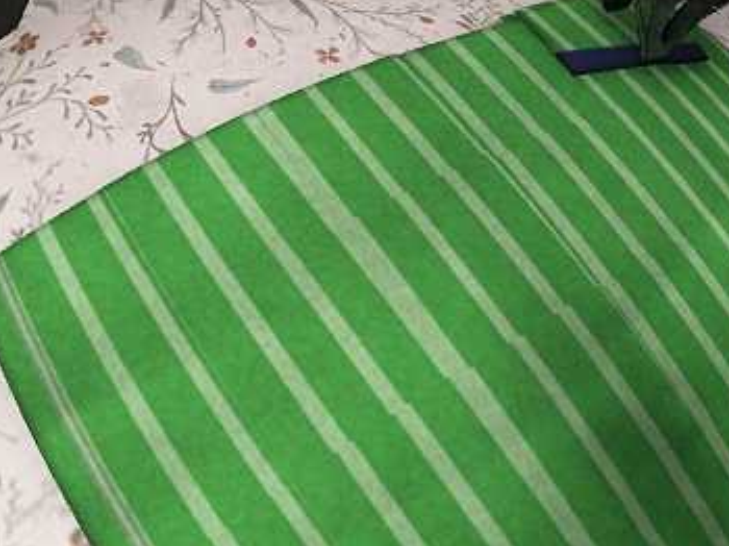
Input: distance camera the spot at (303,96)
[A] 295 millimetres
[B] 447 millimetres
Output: [A]
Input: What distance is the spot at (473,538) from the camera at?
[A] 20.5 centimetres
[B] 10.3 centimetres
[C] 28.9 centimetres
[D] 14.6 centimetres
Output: [A]
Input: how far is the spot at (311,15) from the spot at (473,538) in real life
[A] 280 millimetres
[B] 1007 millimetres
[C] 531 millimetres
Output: [A]
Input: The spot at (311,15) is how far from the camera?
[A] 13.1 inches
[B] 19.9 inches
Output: [A]
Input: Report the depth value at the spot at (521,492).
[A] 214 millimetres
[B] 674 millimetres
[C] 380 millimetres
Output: [A]
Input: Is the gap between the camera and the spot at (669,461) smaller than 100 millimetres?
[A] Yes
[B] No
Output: [B]
